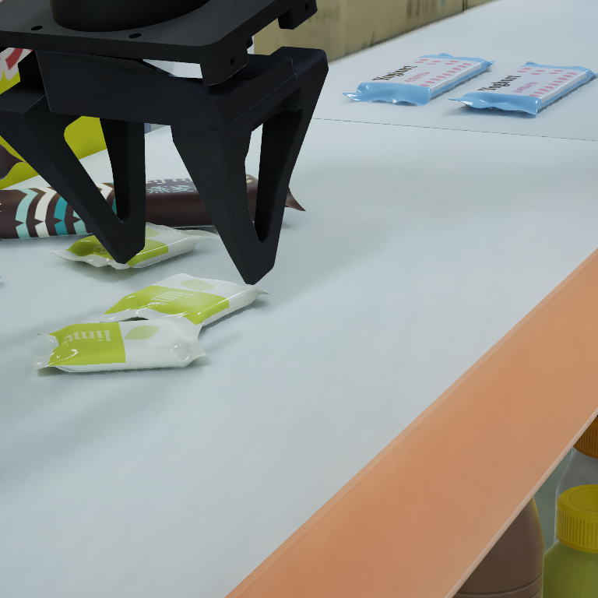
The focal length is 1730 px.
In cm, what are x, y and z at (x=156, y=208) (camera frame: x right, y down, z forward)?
(-6.0, -3.8, 72.6)

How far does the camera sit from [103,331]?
22.78 inches

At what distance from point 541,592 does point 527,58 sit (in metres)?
0.425

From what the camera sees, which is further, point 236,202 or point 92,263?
point 92,263

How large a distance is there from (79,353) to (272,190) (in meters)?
0.090

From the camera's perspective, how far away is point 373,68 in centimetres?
111.6

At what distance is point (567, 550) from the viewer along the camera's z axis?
2.900ft

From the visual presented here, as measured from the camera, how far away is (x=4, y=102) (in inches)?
23.18

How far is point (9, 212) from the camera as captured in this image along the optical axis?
28.07 inches

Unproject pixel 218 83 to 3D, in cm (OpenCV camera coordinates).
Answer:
(-2.5, -6.7, 54.1)

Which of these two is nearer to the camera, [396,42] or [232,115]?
[232,115]

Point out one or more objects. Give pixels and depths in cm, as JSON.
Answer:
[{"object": "little green sweet", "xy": [200, 307], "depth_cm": 60.3}, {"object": "light blue bar", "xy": [421, 75], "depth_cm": 104.0}]

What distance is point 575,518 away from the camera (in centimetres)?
87.2

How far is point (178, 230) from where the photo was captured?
2.334 feet

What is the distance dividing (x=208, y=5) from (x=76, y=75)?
48 millimetres

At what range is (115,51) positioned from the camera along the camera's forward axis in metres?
0.543

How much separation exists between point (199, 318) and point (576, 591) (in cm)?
35.5

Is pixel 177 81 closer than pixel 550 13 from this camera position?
Yes
